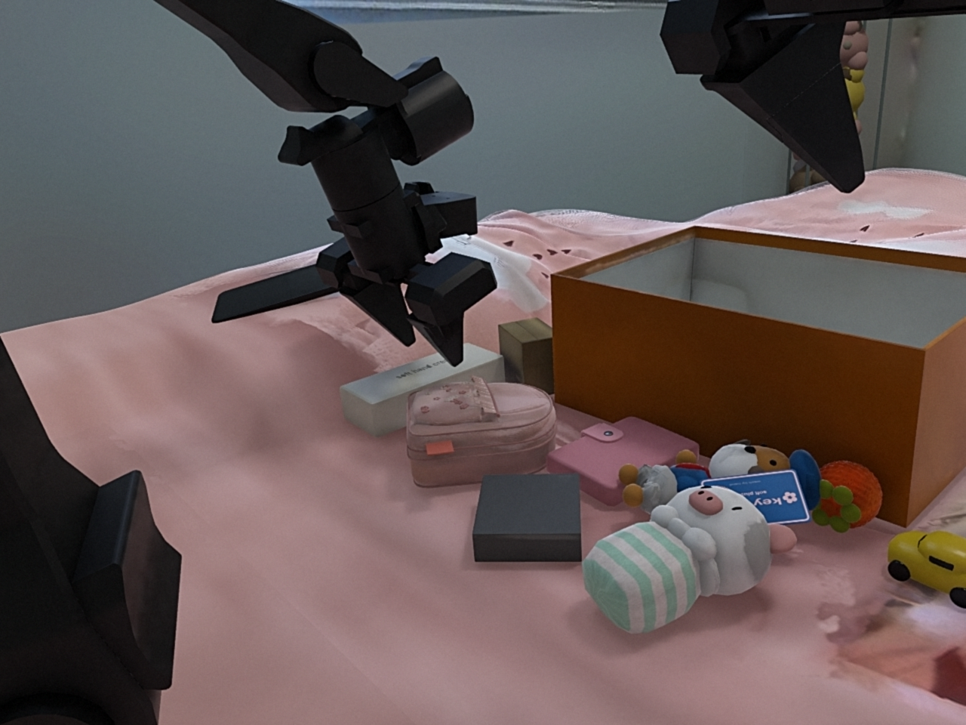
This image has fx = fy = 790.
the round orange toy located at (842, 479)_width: 38 millimetres
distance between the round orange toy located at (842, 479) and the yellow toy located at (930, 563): 65 millimetres
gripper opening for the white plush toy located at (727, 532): 53 millimetres
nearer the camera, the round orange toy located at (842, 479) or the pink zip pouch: The round orange toy
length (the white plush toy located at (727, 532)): 100 millimetres
